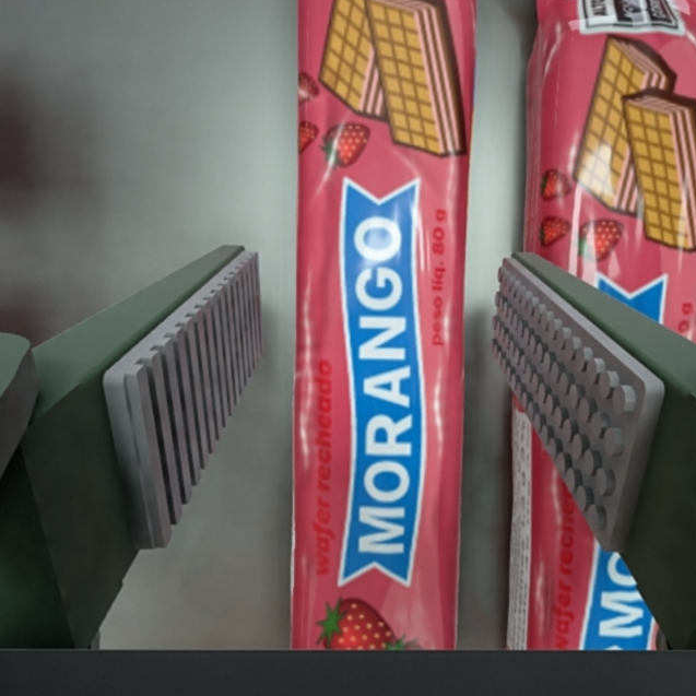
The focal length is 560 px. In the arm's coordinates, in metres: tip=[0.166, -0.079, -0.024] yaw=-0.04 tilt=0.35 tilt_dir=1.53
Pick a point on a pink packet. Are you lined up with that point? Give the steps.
Pink packet: at (377, 40)
Spot straight below the gripper: (377, 305)
Gap right in the image ≈ -0.001 m
Gap up in the image ≈ 0.057 m
Image right, in the arm's axes = (cos(yaw), sin(yaw)) = (cos(-0.04), sin(-0.04)) = (0.999, -0.040)
Image up, in the arm's axes = (-sin(yaw), cos(yaw)) = (0.040, 0.999)
Move = gap right × image right + gap up × image up = -0.001 × (0.999, -0.040) + 0.057 × (0.040, 0.999) = (0.001, 0.057) m
Target = tip + move = (0.166, -0.079) + (0.001, 0.057) = (0.167, -0.022) m
Distance to move = √(0.001² + 0.057²) = 0.057 m
Lined up (within 0.02 m)? 0.057 ≥ 0.02, so no
